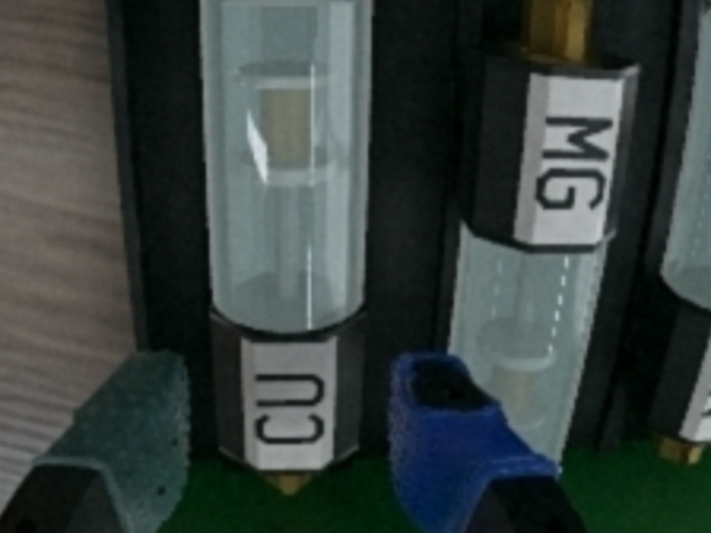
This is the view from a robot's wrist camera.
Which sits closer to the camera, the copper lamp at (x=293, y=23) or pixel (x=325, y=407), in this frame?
The copper lamp at (x=293, y=23)

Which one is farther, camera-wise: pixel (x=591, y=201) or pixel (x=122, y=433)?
Pixel (x=591, y=201)

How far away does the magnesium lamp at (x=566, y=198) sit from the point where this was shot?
11.7 centimetres

